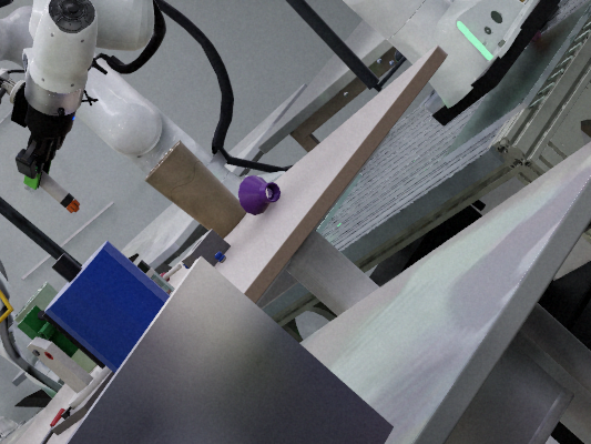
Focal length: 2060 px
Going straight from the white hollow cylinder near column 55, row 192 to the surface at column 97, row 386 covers 1.0 ft.
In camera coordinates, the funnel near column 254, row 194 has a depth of 10.2 ft.
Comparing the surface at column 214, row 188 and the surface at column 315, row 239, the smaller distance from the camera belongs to the surface at column 315, row 239.
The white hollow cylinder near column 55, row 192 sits 10.6 ft from the camera.
